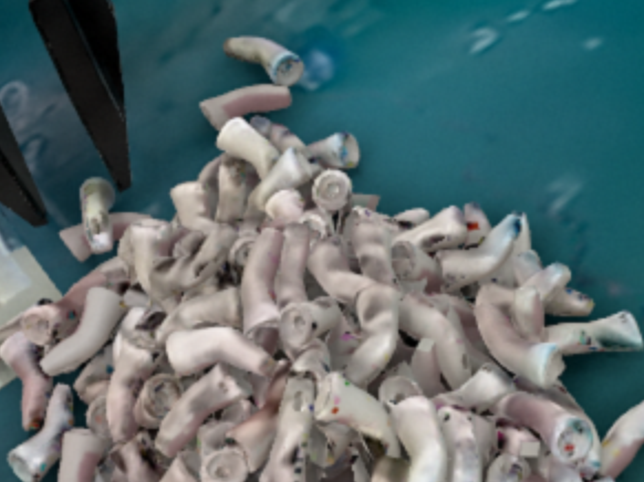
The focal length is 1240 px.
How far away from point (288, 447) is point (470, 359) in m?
0.050

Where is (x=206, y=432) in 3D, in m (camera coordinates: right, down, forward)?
(-0.023, 0.037, 0.246)

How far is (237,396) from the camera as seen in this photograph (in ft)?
0.798

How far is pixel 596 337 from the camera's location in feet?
0.849

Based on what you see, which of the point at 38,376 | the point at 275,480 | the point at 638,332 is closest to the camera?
the point at 275,480

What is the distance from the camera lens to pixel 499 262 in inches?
10.48

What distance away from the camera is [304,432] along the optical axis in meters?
0.230

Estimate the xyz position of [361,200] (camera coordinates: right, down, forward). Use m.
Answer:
(0.009, -0.009, 0.285)

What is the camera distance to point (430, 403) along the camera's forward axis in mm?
236

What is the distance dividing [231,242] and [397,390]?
4.7 centimetres

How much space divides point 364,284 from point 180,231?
0.153ft

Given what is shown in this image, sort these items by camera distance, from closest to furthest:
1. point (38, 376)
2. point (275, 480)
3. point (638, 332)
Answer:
point (275, 480) → point (638, 332) → point (38, 376)

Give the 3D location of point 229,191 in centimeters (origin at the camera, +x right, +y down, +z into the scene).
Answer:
(-2.2, -1.2, 28.8)

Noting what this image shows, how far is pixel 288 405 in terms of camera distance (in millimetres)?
232

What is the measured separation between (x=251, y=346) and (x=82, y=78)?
77mm

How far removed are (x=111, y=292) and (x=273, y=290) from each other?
0.043 m

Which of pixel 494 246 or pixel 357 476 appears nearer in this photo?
pixel 357 476

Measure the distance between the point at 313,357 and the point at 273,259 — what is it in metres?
0.026

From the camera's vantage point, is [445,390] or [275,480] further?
[445,390]

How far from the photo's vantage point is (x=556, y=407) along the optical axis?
24.6cm

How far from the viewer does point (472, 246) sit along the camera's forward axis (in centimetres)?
27.5

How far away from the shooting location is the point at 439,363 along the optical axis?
0.255 metres

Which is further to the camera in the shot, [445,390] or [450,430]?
[445,390]
